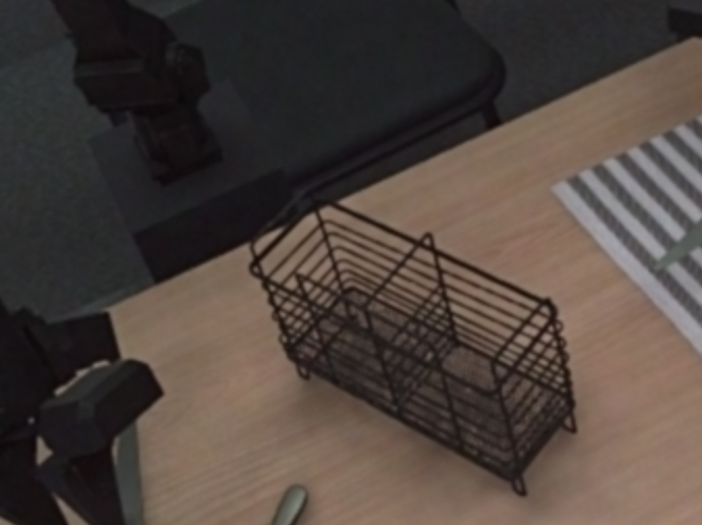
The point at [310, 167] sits 139.3 centimeters from the camera.
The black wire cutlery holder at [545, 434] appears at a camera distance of 87.8 centimeters.
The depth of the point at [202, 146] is 115.4 centimeters.
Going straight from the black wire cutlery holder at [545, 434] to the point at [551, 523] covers 6.2 centimeters.
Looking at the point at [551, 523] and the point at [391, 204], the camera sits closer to the point at [551, 523].
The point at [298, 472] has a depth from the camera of 92.1 centimeters.
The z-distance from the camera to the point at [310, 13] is 155.0 centimeters.
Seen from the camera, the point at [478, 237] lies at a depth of 103.4 centimeters.
